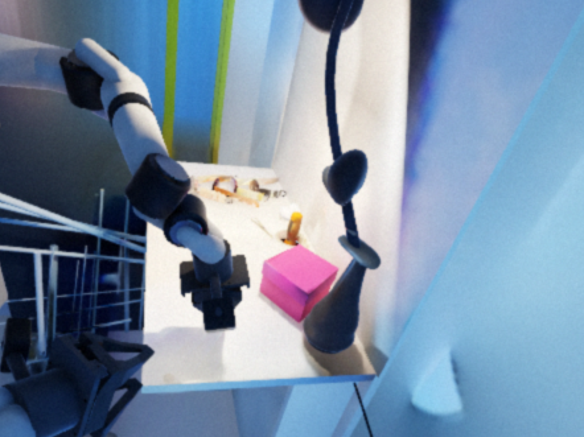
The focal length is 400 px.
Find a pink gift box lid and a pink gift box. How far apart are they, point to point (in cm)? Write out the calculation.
Pink gift box lid: pixel (312, 277), depth: about 71.7 cm
Pink gift box: pixel (275, 293), depth: about 74.6 cm
Gap in the image plane: about 7.1 cm
Depth gap = 74.6 - 71.7 = 2.9 cm
Distance = sqrt(gap in the image plane^2 + depth gap^2) = sqrt(7.1^2 + 2.9^2) = 7.7 cm
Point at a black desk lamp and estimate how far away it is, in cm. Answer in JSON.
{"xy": [336, 313], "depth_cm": 62.2}
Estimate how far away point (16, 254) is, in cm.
167.0
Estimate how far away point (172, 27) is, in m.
1.27
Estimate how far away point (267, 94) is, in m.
1.44
